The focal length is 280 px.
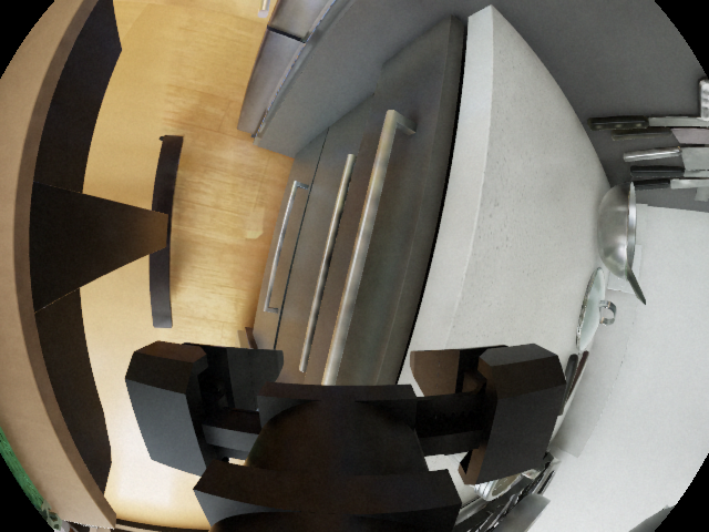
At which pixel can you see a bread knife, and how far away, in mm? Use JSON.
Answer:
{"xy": [598, 125], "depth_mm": 276}

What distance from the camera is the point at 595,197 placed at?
14.11 inches

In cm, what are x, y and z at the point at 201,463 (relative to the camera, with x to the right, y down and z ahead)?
(-6.2, 8.0, 7.9)

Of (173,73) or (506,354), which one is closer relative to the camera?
(506,354)

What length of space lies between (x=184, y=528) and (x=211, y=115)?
219.8 cm

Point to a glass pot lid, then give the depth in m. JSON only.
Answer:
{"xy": [594, 290], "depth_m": 0.364}

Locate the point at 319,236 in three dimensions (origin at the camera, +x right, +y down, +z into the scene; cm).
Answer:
(-6.7, -5.7, 52.9)

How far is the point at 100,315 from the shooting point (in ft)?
2.33

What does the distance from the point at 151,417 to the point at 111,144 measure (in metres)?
1.09

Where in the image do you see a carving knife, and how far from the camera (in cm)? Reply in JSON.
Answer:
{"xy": [637, 173], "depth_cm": 31.4}

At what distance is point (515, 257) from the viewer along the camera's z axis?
0.23 m

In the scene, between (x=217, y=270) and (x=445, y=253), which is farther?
(x=217, y=270)

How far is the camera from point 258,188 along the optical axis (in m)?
0.94

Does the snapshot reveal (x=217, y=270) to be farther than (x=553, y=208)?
Yes

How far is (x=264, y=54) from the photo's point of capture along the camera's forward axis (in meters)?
0.40

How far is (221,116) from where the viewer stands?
83.1 centimetres

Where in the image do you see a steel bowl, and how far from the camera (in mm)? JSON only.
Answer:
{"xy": [616, 204], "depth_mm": 311}

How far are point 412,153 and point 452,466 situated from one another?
340mm

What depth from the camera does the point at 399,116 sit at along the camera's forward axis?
9.30 inches

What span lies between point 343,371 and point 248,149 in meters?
0.91

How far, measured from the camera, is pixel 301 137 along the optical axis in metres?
0.77
